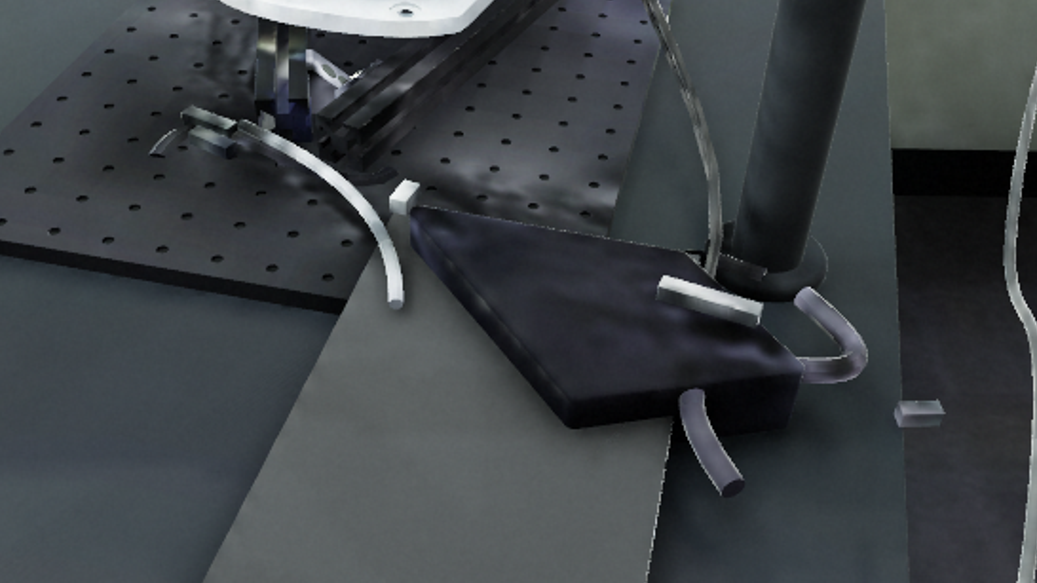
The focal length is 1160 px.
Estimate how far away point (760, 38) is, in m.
0.728
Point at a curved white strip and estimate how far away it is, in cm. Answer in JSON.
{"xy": [346, 187], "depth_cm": 54.0}
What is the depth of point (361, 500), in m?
0.413
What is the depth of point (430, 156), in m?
0.587
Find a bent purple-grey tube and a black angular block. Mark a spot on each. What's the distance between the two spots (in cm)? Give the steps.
Bent purple-grey tube: pixel (834, 329), depth: about 48.1 cm
Black angular block: pixel (530, 285), depth: about 48.1 cm
Difference in the image plane: about 12.7 cm
Depth difference = 48.1 - 48.1 = 0.0 cm
Distance = sqrt(difference in the image plane^2 + depth difference^2) = sqrt(12.7^2 + 0.0^2) = 12.7 cm
